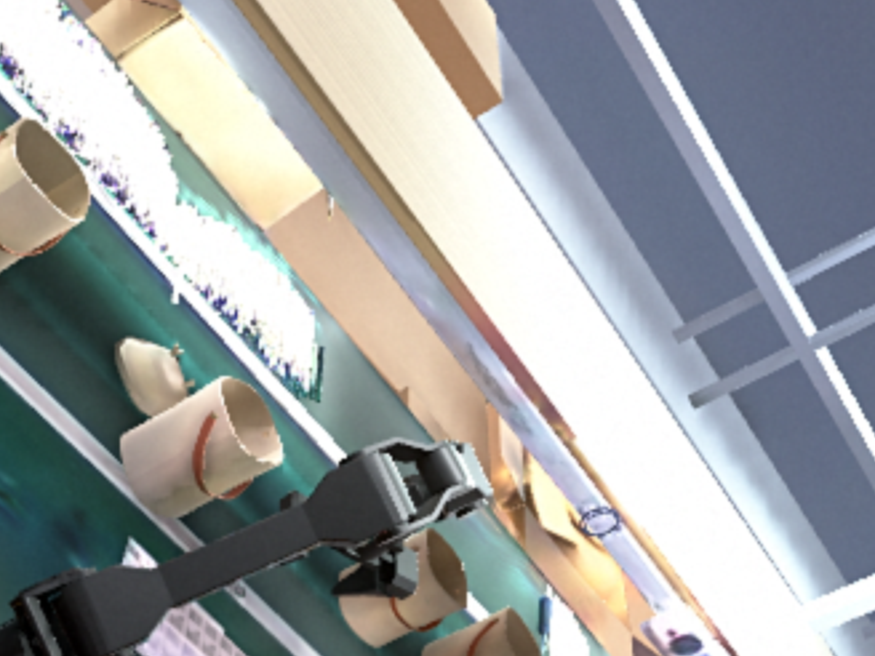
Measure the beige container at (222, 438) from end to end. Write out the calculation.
Real size ≈ 17.8 cm
Endpoints: (133, 492), (269, 412)
Size in pixels = √((269 - 133)² + (492 - 412)²) = 158 px
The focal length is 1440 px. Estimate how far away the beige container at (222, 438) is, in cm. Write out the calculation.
Depth = focal length × real size / size in pixels = 1440 × 17.8 / 158 = 162.2 cm
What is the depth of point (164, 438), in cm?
156.1
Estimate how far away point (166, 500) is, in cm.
157.6
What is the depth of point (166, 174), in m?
1.957
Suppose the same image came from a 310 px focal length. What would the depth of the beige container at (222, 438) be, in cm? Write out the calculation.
Depth = focal length × real size / size in pixels = 310 × 17.8 / 158 = 34.9 cm
